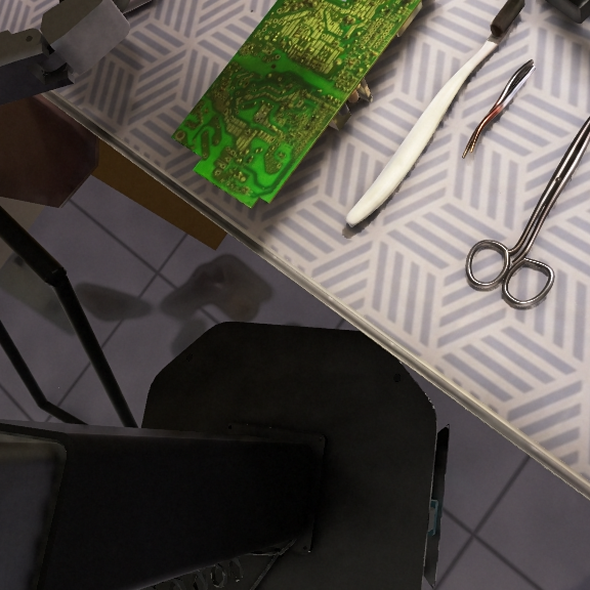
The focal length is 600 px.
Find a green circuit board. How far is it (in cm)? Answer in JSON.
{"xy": [290, 108], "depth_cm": 41.0}
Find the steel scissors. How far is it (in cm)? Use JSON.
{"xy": [559, 174], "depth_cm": 38.6}
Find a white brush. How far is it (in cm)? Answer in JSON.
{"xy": [434, 110], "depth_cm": 41.4}
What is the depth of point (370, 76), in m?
0.450
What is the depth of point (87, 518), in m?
0.486
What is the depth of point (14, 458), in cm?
42.8
